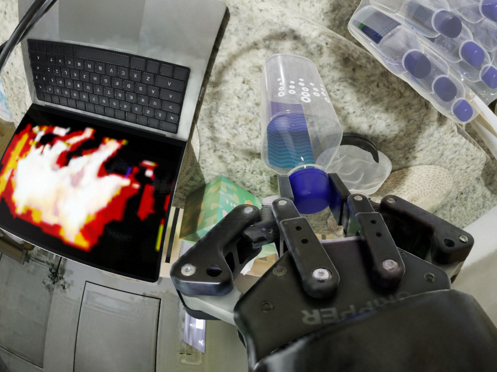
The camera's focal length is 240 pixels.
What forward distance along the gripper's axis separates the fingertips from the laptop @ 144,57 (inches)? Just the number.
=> 5
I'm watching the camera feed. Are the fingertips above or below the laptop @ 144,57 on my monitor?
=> below
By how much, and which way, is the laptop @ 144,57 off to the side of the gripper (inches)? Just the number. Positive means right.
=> -7
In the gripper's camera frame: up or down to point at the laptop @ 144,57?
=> up
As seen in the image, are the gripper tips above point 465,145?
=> no
